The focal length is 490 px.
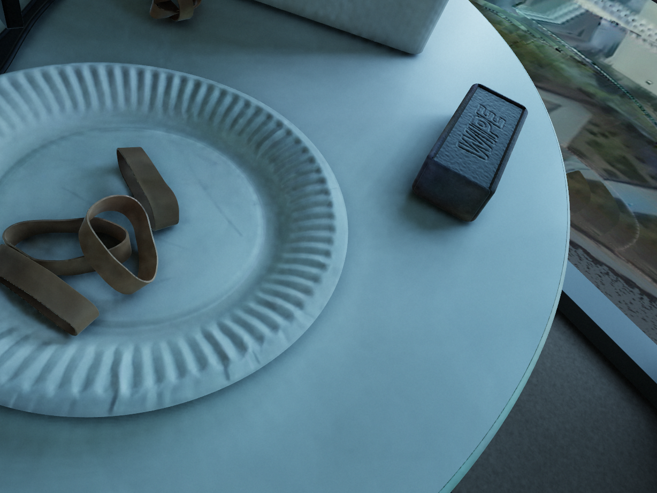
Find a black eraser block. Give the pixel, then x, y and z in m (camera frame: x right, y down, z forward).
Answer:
[448, 170], at (0.076, -0.048, 0.312)

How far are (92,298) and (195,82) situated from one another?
0.533 ft

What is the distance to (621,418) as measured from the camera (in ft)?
5.25

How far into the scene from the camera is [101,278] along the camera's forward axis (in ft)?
0.78

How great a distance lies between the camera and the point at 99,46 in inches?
13.82

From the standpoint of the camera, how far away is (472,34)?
20.36 inches

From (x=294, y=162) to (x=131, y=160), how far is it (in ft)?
0.30

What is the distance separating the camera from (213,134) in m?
0.32

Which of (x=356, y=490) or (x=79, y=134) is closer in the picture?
(x=356, y=490)

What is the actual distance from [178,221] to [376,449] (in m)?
0.15

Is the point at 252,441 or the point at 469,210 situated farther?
the point at 469,210

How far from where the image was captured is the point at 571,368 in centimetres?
167.7

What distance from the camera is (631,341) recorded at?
5.645ft

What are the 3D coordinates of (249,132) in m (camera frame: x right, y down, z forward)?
(-0.051, -0.073, 0.314)

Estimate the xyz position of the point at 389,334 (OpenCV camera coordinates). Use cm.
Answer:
(3.3, 4.7, 26.1)

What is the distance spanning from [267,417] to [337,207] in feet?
0.40

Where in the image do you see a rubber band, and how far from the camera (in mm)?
(162, 201), 254 mm

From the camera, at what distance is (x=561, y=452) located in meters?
1.47
